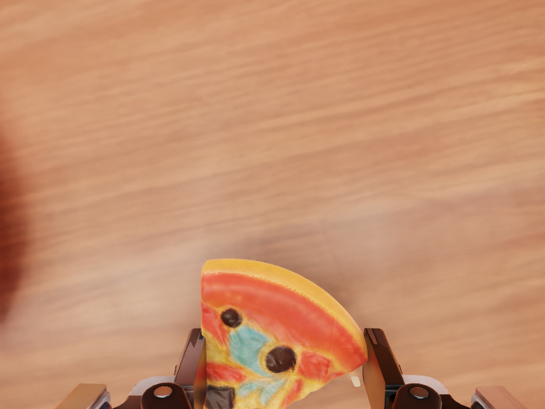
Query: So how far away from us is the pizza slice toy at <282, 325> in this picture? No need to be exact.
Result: about 17 centimetres
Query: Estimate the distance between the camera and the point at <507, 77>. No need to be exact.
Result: about 19 centimetres
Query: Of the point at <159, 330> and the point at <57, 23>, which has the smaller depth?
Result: the point at <57, 23>
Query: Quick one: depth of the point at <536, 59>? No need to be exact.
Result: about 19 centimetres
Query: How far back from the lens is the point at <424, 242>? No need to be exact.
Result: about 21 centimetres
